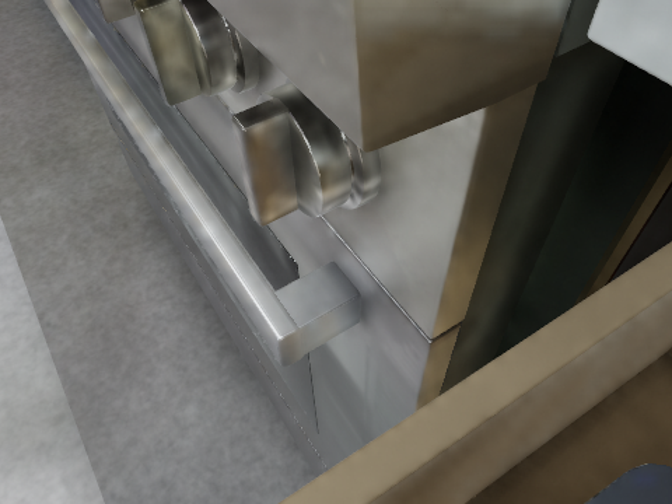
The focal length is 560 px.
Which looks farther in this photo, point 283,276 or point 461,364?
point 283,276

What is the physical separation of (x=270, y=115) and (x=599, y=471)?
0.163 meters

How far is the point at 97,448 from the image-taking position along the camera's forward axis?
0.869m

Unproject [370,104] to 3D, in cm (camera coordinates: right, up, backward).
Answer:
(0.7, 2.9, -11.0)

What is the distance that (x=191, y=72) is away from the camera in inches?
10.30

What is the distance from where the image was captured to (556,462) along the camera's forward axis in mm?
193

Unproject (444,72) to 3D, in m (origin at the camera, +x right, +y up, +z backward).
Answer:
(0.022, 0.037, -0.117)

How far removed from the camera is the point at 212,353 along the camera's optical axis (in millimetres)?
969

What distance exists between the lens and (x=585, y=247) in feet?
0.700

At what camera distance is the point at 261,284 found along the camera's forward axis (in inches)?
10.97

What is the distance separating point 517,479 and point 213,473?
747mm

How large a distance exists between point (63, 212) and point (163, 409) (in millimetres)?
535

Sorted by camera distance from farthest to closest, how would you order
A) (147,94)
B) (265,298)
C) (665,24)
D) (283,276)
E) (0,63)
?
(0,63), (147,94), (283,276), (265,298), (665,24)

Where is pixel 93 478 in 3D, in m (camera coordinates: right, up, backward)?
(-0.373, -0.347, -0.843)

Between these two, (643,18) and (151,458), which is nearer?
(643,18)

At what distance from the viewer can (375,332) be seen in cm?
28.3

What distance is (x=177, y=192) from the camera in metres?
0.323

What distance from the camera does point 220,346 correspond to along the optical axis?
97.7cm

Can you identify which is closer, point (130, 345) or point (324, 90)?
point (324, 90)

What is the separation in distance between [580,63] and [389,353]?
0.548 ft

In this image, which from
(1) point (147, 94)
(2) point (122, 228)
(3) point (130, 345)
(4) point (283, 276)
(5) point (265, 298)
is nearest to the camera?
(5) point (265, 298)

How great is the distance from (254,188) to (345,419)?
289 millimetres
